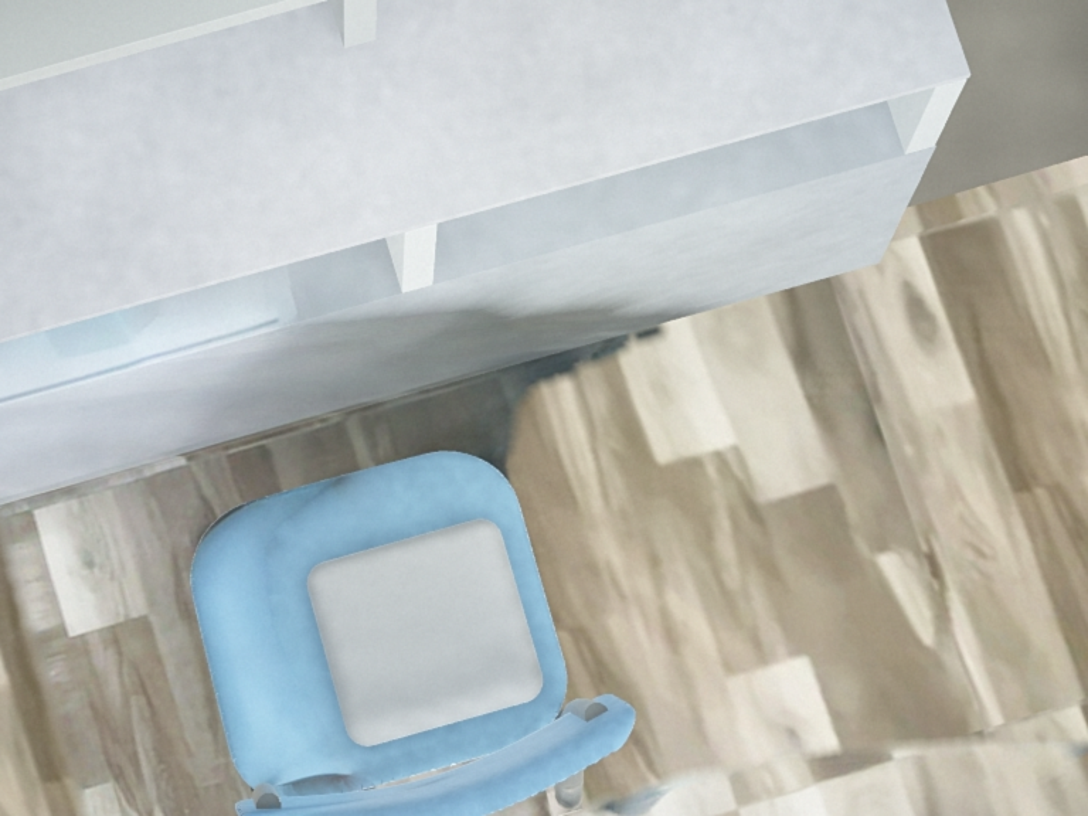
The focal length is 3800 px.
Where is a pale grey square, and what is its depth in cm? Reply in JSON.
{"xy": [408, 608], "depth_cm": 429.7}
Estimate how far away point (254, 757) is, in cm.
428.8
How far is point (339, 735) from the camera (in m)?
4.308
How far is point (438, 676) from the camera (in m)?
4.273
